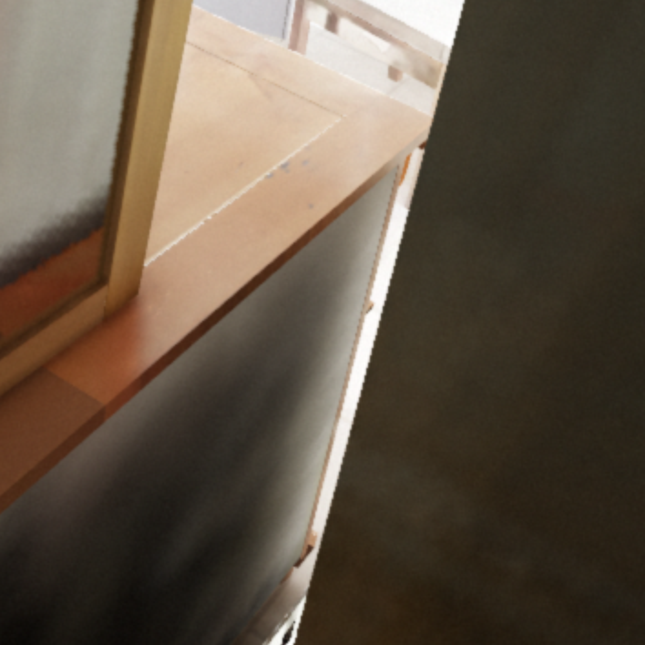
Not the pixel distance, the real one: how far is the spot at pixel (589, 146) from the spot at pixel (99, 576)?
Answer: 65.1 centimeters
closer to camera: the spot at pixel (432, 299) or the spot at pixel (589, 146)?
Answer: The spot at pixel (589, 146)
the depth at the spot at pixel (228, 235)?
Answer: 104.1 centimeters
Quick one: depth of the spot at pixel (312, 485)?
Answer: 160.6 centimeters
